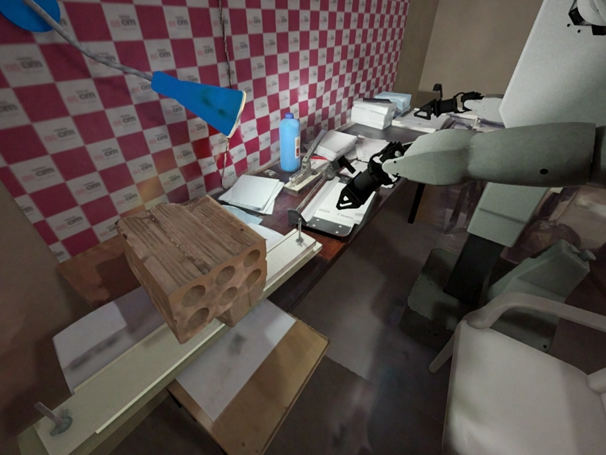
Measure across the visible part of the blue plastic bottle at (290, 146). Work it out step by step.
True size ≈ 20.0 cm
Edge pixels: (290, 119), (290, 171)
Size in the image = 171 - 119 = 52 px
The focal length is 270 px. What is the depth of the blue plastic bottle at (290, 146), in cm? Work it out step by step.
Depth = focal length · true size / size in the image = 270 · 20.0 / 52 = 103.8 cm
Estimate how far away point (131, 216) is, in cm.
40.7
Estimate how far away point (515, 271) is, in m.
1.100
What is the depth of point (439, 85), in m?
1.175
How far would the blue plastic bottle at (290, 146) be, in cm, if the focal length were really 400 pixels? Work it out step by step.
Depth = focal length · true size / size in the image = 400 · 20.0 / 52 = 153.8 cm
